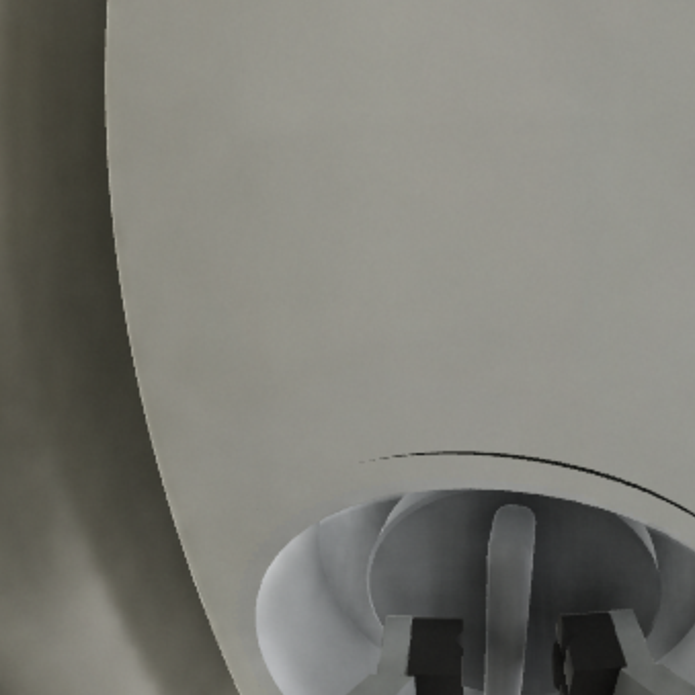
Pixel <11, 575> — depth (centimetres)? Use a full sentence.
Measured from the camera, pixel <11, 575> is 9.4 cm away.
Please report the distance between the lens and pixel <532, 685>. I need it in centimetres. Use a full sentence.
Seen from the camera, pixel <532, 685> lies at a depth of 11.1 cm.
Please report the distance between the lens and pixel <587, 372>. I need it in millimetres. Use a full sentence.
Measured from the camera, pixel <587, 372> is 60 mm away.
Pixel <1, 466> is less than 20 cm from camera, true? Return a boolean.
True
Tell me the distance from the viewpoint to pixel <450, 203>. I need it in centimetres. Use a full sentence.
From the lens, pixel <450, 203> is about 6.0 cm away.
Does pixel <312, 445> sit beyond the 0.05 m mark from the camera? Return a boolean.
True
